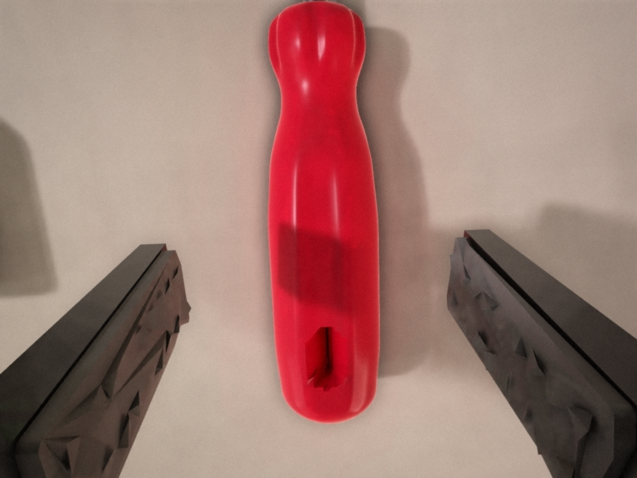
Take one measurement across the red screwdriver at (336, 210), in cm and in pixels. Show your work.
True size ≈ 2.7 cm
Opposite edges: (268, 213), (377, 209)
Size in pixels = √((377 − 268)² + (213 − 209)²) = 109 px
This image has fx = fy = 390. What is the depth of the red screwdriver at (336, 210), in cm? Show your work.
Distance = focal length × true size / size in pixels = 390 × 2.7 / 109 = 9.7 cm
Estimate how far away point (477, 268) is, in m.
0.06
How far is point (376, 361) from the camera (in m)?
0.10
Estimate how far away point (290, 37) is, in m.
0.09
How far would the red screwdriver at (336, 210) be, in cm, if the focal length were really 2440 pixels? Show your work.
Distance = focal length × true size / size in pixels = 2440 × 2.7 / 109 = 60.4 cm
